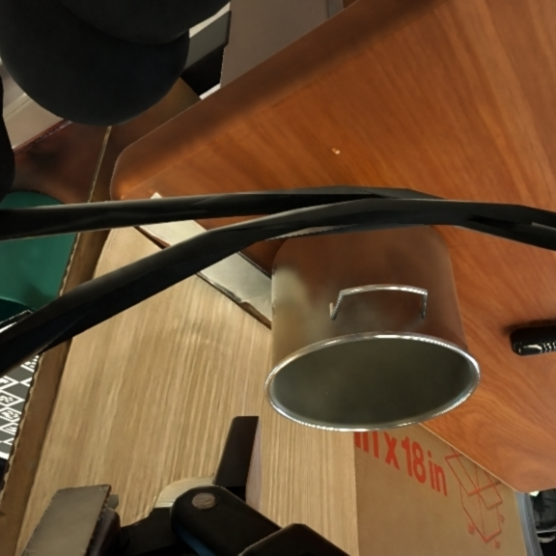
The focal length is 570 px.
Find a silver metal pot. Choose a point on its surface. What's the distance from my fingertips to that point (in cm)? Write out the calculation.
Where the fingertips would meet: at (405, 423), depth ≈ 16.8 cm
Silver metal pot: at (375, 364), depth ≈ 30.9 cm
Forward = object depth − fingertip depth = 30.9 − 16.8 = 14.1 cm
Right of the fingertips ≈ 0.2 cm
Down from the fingertips ≈ 0.4 cm
Straight-line distance = √(forward² + right² + down²) = √(14.1² + 0.2² + 0.4²) = 14.1 cm
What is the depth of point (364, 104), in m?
0.211
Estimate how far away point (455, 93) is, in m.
0.208
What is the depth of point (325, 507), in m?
0.329
